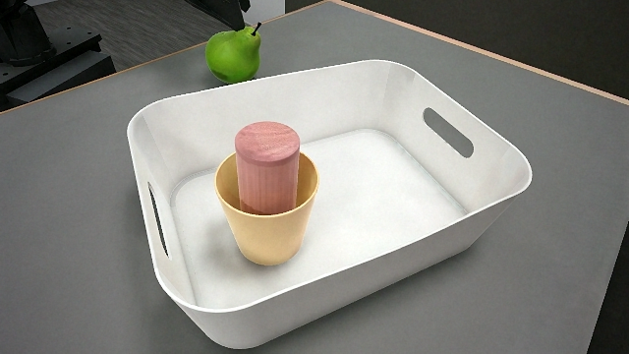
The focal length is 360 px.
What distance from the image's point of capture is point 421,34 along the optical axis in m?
0.66

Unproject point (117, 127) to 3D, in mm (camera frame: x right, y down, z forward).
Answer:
(-230, -58, 416)

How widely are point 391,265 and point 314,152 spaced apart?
191mm

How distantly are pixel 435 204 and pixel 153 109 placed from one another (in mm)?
277

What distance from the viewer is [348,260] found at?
30.4 centimetres

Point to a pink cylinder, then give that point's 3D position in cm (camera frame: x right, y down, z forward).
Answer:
[264, 161], at (-3.1, -1.0, 22.6)

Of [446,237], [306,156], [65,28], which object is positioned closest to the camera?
[446,237]

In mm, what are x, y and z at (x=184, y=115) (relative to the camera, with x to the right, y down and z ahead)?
(-119, -56, 325)

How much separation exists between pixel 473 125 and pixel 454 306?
15.7 centimetres

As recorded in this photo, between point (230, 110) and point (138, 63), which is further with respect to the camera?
point (138, 63)

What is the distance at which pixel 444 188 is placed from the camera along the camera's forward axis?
1.210 ft

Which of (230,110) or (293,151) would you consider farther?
(230,110)

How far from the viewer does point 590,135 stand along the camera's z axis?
1.507ft

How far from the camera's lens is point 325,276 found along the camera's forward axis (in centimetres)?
19.7

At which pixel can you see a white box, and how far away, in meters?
(378, 213), 0.342 meters

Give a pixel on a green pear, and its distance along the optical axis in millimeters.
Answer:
(239,46), 439 millimeters

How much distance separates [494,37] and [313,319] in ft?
2.44

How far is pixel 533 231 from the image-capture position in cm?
34.1

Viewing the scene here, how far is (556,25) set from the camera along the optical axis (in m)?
0.68

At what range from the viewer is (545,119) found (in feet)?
1.57
